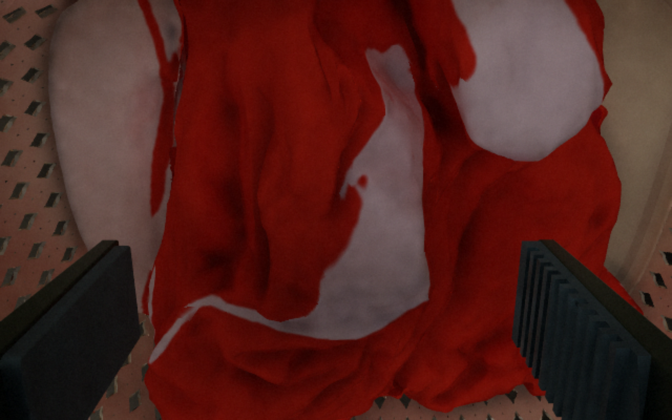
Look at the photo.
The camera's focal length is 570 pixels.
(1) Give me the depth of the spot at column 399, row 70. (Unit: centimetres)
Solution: 17.7 cm.
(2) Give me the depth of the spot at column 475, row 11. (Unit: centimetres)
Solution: 12.8 cm.
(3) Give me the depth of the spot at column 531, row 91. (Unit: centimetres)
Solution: 13.0 cm.
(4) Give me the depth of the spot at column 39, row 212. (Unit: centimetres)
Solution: 20.9 cm.
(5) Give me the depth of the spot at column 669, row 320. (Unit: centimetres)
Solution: 29.6 cm.
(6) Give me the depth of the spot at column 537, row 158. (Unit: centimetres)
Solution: 14.3 cm.
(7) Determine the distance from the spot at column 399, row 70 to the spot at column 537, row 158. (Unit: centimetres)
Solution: 5.5 cm.
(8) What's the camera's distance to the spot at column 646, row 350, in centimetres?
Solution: 8.2 cm.
